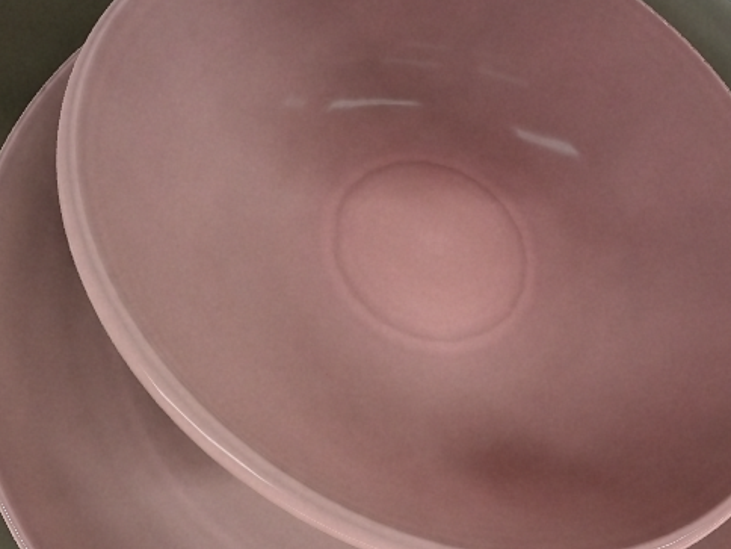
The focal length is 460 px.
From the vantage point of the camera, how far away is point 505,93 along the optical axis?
0.362ft

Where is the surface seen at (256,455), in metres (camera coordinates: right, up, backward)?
(-0.007, -0.012, -0.029)

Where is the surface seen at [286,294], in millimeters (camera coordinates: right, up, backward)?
(-15, -4, -84)

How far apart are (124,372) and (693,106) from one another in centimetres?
13.3

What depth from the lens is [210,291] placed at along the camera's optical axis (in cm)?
6.9

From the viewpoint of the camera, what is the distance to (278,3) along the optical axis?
0.270ft

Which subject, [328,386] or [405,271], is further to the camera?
[405,271]

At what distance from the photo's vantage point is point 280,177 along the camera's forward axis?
9.5cm

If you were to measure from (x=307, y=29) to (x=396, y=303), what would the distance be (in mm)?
63

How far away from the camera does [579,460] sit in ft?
0.20

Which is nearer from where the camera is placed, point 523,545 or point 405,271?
point 523,545

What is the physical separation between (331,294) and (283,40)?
55 millimetres

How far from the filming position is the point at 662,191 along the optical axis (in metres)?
0.09

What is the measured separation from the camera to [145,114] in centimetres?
5.9

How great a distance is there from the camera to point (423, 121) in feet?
0.37

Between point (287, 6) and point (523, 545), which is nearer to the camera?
point (523, 545)

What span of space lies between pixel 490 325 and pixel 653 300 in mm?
37

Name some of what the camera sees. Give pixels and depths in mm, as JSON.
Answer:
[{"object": "pink bowl", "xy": [422, 123], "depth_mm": 111}]
